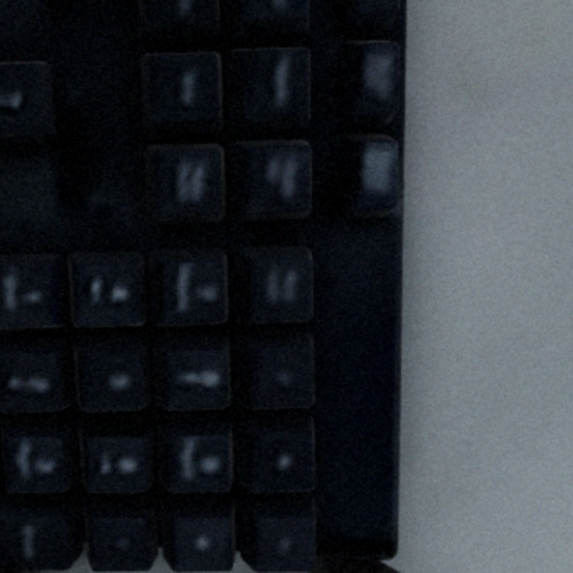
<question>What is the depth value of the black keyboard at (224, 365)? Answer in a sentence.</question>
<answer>I'd estimate 13 cm.</answer>
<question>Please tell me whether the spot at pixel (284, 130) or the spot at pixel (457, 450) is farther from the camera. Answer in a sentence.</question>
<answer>The spot at pixel (457, 450) sits farther back.</answer>
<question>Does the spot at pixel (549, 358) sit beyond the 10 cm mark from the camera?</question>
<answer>yes</answer>
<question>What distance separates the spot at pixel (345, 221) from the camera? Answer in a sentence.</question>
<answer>I'd say 14 cm.</answer>
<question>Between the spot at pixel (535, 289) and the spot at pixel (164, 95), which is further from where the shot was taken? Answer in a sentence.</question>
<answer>The spot at pixel (535, 289), it's more distant.</answer>
